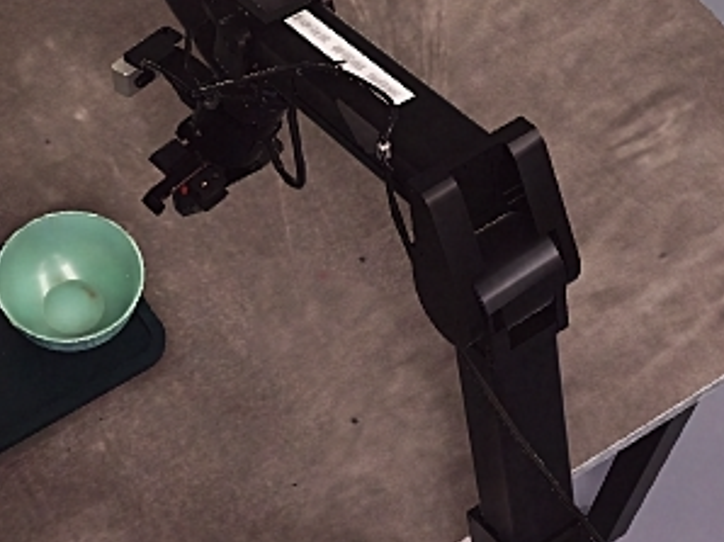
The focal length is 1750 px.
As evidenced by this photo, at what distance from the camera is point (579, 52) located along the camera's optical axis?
5.330 feet

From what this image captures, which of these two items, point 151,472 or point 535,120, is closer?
point 151,472

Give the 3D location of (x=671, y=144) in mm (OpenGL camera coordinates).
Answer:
(278, 114, -1580)

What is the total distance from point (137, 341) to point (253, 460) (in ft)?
0.465

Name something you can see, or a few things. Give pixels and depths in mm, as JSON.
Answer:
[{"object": "mint green bowl", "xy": [91, 261], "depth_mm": 1454}]

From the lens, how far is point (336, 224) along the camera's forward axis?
151.2 centimetres

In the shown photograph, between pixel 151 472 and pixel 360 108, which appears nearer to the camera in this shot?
pixel 360 108

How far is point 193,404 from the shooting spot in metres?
1.418

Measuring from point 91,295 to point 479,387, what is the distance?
45.7 cm

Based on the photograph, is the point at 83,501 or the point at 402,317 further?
the point at 402,317

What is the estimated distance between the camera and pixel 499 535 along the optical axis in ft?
4.051

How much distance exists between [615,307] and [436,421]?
19.1 centimetres

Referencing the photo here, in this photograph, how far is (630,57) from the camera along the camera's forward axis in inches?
64.02

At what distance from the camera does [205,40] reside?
1.235 meters

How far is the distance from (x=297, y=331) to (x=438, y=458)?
15.9 centimetres

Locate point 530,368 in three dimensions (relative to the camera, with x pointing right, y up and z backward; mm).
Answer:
(105, -60, -1094)

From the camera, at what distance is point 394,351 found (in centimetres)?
145.6

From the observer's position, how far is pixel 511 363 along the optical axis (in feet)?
3.542
